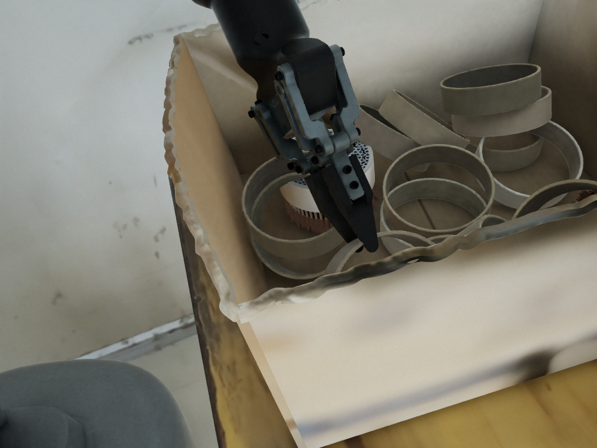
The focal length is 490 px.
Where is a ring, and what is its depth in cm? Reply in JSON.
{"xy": [399, 195], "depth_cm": 46.4}
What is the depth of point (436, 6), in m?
0.458
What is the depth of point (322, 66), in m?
0.266
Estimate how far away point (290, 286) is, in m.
0.420
